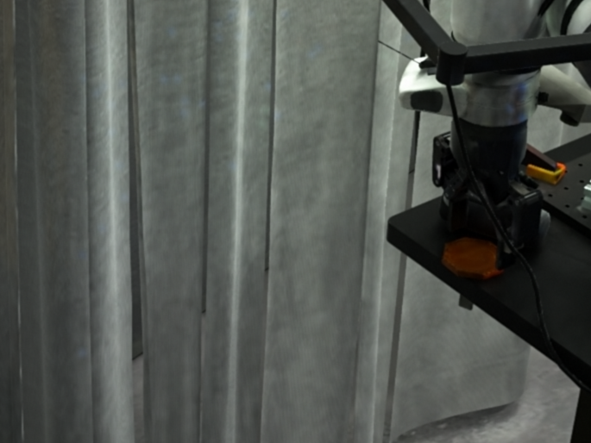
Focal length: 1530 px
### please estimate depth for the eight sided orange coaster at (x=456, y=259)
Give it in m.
1.58 m or so.

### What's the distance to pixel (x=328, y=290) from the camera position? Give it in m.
2.15 m, roughly.

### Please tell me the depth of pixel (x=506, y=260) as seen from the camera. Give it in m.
About 1.54 m.

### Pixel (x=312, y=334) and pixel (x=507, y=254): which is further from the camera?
Pixel (x=312, y=334) is farther.

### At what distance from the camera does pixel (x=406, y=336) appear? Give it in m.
Estimated at 2.43 m.

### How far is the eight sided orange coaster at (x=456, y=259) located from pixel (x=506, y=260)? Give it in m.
Somewhere around 0.06 m.

